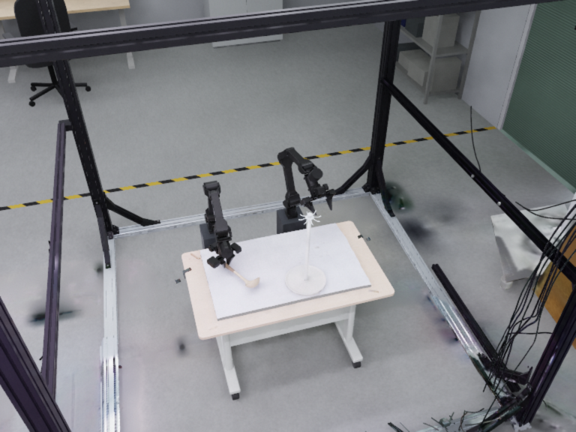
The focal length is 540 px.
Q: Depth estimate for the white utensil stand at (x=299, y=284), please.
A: About 9.0 ft.
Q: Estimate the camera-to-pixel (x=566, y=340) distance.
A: About 7.8 ft.
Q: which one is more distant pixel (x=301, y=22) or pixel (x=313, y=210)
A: Pixel (x=313, y=210).
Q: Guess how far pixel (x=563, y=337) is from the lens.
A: About 7.7 ft.
